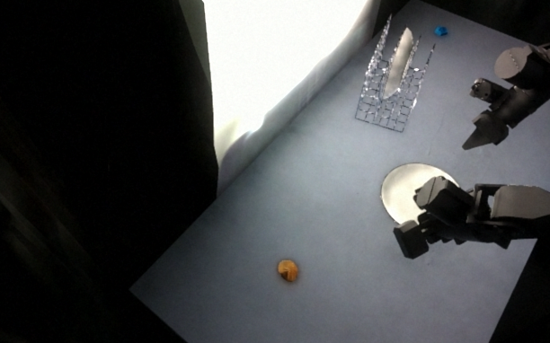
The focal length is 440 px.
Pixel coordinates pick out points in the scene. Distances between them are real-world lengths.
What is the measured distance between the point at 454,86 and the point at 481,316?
2.002ft

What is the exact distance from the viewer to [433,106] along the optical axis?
114.9 centimetres

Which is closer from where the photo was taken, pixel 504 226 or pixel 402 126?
pixel 504 226

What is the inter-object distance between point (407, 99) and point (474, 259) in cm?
44.8

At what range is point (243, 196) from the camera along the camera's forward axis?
3.289 feet

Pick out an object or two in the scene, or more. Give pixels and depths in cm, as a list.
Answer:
- silver wire rack [385, 28]: 108.6 cm

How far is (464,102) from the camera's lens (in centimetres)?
115.5

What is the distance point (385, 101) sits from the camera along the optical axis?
1.159 m

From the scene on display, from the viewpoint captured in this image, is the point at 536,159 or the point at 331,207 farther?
the point at 536,159

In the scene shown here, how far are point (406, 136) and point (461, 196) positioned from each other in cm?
42.9

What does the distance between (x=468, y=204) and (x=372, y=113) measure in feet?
1.622

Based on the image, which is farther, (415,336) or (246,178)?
(246,178)

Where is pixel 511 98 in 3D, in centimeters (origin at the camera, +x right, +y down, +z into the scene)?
(43.9, -13.6, 82.5)

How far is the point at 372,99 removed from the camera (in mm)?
1165

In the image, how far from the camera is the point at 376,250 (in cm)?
92.7

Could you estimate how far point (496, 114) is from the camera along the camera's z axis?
2.777ft

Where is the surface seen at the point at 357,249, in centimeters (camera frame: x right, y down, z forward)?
(17.1, 16.1, 92.9)

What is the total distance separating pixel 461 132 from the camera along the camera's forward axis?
1100 millimetres
